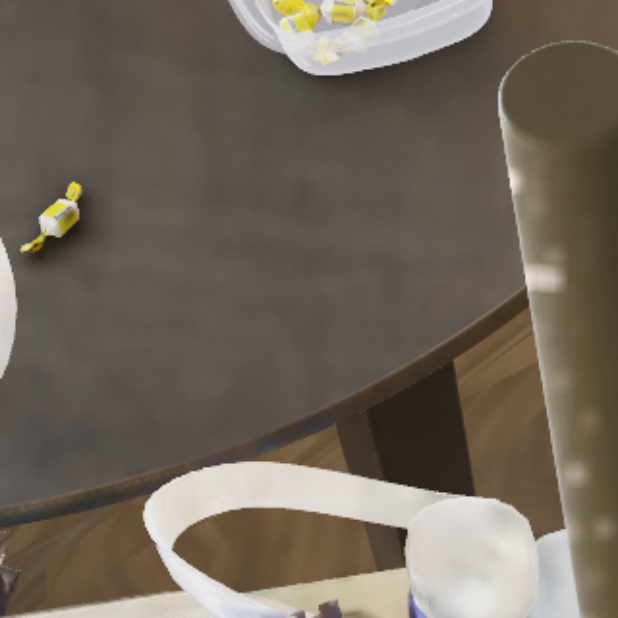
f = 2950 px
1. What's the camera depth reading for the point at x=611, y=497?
Approximately 0.76 metres.
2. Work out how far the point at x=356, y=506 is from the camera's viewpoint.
I'd say 1.33 metres.
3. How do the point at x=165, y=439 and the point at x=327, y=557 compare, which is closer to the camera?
That's the point at x=165, y=439.
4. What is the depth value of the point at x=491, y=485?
It's 2.44 metres away.
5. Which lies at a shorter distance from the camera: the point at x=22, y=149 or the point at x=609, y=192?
The point at x=609, y=192 is in front.
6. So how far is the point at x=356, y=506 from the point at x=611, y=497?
0.57 metres
